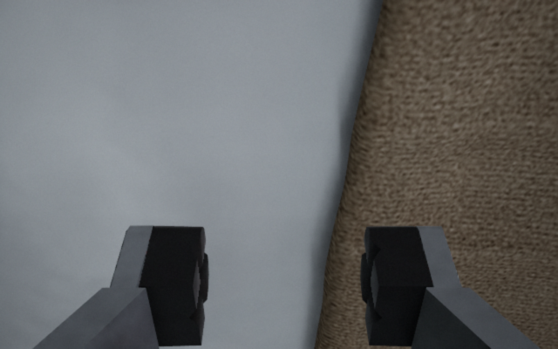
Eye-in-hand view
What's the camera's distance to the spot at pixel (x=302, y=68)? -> 190 mm.
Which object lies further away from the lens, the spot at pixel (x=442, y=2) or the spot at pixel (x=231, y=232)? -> The spot at pixel (x=231, y=232).
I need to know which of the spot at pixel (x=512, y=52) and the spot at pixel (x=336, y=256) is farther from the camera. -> The spot at pixel (x=336, y=256).
